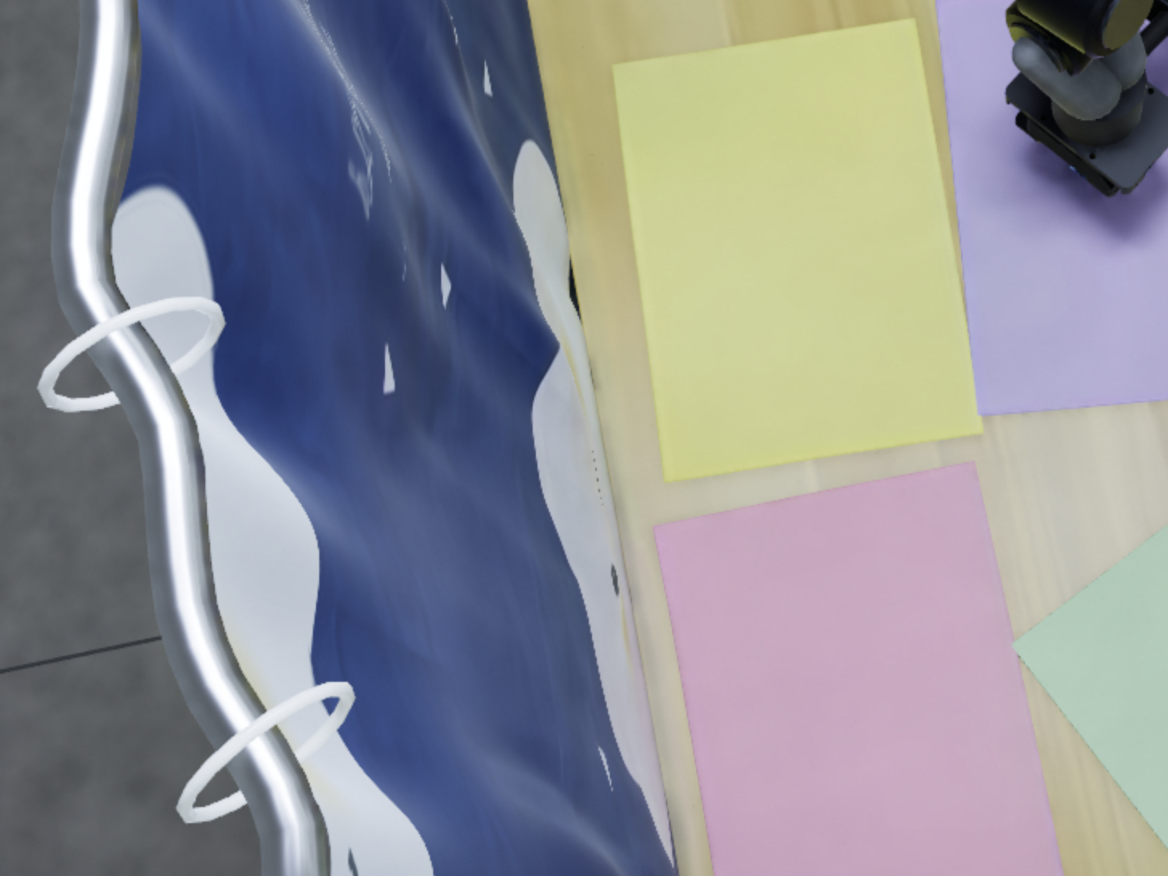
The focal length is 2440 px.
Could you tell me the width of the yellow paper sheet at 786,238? 0.21 m
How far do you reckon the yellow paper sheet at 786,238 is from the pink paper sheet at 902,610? 0.26 m
